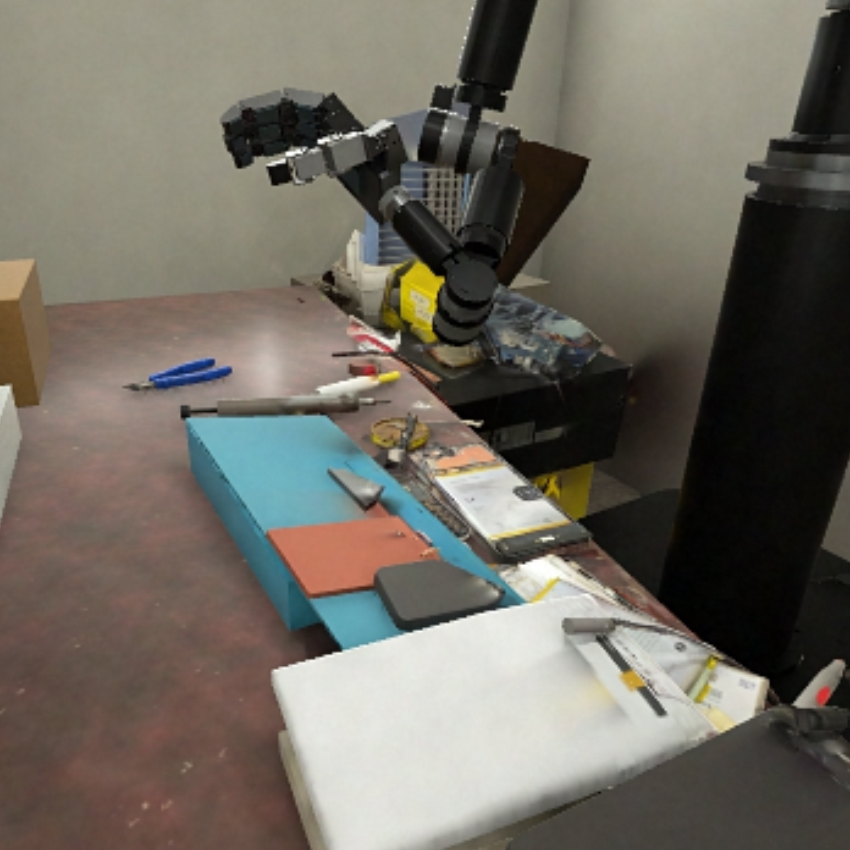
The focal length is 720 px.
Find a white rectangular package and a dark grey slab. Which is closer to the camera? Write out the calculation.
White rectangular package: pixel (404, 751), depth: about 29.0 cm
Dark grey slab: pixel (426, 589), depth: about 39.4 cm
Depths: 29.0 < 39.4
Closer: white rectangular package
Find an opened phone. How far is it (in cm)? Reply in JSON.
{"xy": [487, 494], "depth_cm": 54.8}
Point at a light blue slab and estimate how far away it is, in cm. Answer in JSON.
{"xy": [262, 467], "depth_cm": 52.0}
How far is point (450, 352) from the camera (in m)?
1.23
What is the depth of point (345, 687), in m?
0.32
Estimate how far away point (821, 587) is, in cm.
101.2
